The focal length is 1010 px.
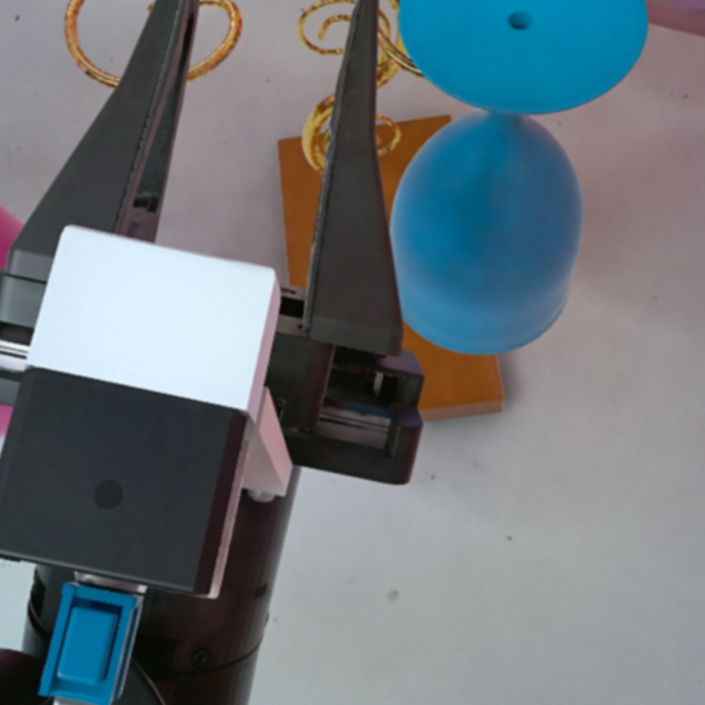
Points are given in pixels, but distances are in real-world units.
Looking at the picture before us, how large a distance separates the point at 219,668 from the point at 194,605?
20 mm

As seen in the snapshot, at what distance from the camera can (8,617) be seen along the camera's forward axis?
577 mm

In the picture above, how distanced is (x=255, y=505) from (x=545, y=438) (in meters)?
0.397

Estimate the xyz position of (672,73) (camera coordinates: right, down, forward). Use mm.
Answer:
(222, -194, 702)

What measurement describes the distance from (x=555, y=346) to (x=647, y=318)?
2.31 inches

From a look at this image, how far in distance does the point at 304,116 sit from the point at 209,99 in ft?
0.246

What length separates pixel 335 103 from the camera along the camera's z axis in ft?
0.678

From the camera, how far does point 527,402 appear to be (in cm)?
60.6

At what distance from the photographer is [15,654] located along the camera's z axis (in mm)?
213

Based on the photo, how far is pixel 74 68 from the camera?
0.760 meters

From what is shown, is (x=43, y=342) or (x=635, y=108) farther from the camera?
(x=635, y=108)

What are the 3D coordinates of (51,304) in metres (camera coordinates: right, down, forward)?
(-0.040, -0.006, 0.131)

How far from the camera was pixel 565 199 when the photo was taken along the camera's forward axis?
0.380 metres

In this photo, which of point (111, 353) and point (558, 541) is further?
point (558, 541)

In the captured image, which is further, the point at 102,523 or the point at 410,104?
the point at 410,104

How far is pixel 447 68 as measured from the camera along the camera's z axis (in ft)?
0.986

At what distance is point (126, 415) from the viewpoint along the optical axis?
0.129 meters

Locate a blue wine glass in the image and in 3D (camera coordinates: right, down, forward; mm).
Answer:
(474, 280), at (47, -28, 390)
